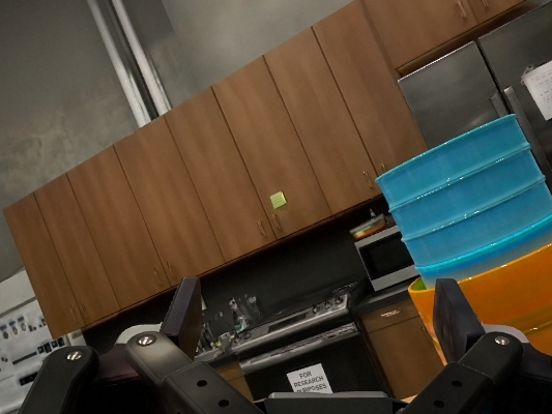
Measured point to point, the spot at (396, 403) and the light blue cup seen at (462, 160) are 12.9 centimeters apart.
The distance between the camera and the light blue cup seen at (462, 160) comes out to 23.2 centimeters.
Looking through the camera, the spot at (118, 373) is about 15.1 centimeters away.
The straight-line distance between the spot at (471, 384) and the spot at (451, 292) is 5.6 centimeters.
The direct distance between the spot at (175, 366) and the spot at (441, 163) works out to 14.6 centimeters.
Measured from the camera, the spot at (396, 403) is 13.4 centimeters away.
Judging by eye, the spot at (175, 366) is 14.4 centimeters from the camera.
